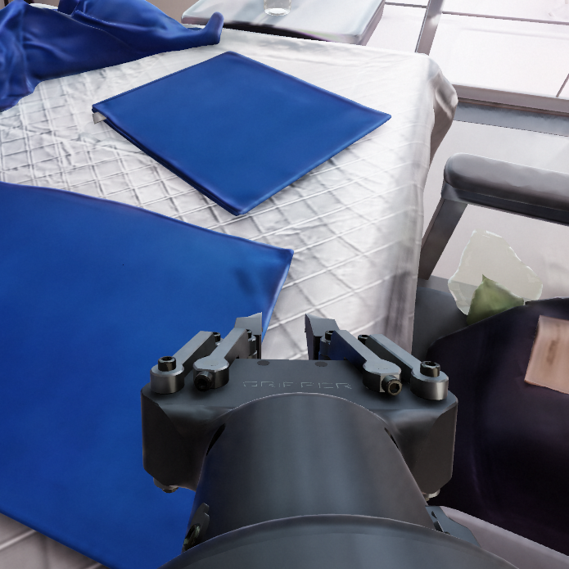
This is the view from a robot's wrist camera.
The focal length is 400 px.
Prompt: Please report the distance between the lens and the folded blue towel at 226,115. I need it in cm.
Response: 56.8 cm.

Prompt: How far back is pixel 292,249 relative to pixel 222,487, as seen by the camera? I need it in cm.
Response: 35.3 cm.

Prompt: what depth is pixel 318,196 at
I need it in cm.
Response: 48.1 cm.

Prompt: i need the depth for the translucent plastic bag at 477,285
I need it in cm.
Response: 66.5 cm.

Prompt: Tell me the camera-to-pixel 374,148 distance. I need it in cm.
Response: 54.8 cm.

